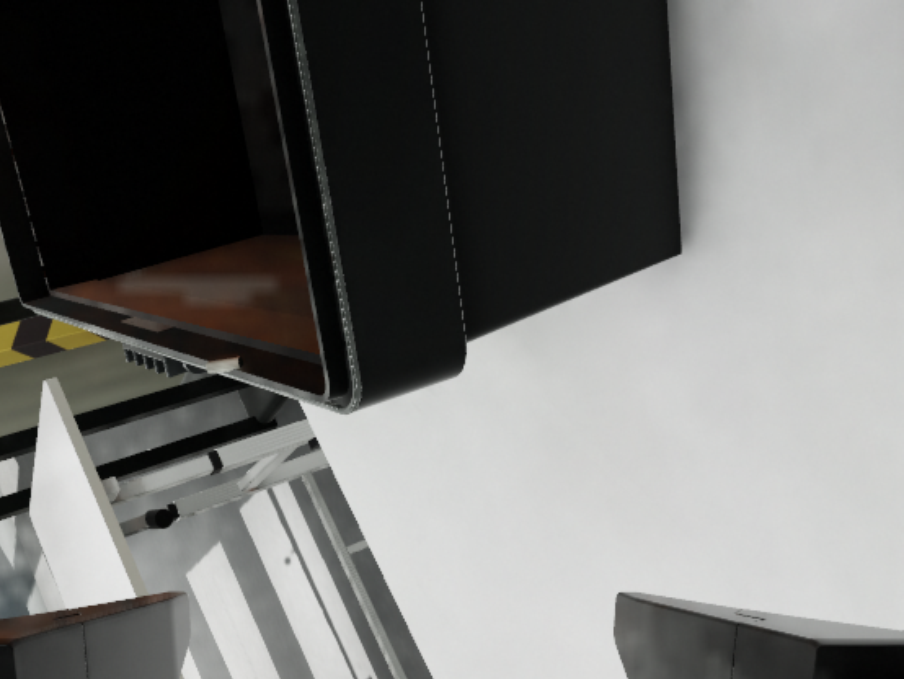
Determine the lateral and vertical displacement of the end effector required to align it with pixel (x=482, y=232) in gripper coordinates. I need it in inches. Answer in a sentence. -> In gripper coordinates, pointing the fingers straight at pixel (x=482, y=232) calls for a shift of 1.0 inches right and 2.7 inches up.
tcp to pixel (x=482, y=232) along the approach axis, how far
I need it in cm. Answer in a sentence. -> The fingertips would draw level with pixel (x=482, y=232) after a forward move of 10.1 centimetres.
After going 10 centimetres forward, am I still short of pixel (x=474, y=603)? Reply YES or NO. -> YES
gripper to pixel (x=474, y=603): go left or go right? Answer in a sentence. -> In the photo, pixel (x=474, y=603) is found to the right of the gripper.
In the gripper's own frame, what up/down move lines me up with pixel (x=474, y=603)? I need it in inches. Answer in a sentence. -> For the arm to point straight at pixel (x=474, y=603), its up/down shift in the end effector's frame is 5.7 inches down.
